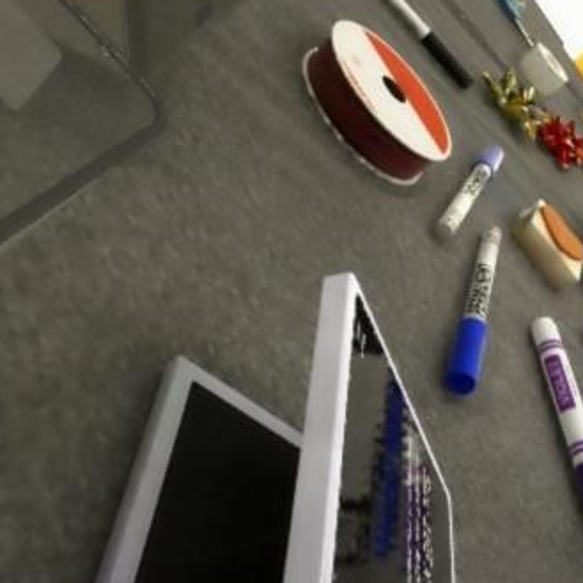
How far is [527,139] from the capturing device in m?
0.684

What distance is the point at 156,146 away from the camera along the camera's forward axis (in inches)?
11.69

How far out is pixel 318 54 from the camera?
42.2 cm

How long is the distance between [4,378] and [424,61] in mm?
475

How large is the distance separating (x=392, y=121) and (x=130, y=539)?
278 millimetres

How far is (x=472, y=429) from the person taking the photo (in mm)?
350

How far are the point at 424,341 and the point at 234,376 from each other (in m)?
0.129

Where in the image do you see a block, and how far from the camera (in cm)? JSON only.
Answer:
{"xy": [539, 243], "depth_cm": 50.8}

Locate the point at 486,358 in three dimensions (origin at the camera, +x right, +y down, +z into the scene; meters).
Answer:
(0.102, 0.034, 0.398)

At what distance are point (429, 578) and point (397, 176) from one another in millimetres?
259

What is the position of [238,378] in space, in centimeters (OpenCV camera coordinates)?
(-1.7, 2.9, 26.1)

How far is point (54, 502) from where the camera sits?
19.3 cm

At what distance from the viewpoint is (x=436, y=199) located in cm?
46.1

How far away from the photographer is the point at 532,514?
0.350 meters

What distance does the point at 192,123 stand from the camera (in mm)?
321
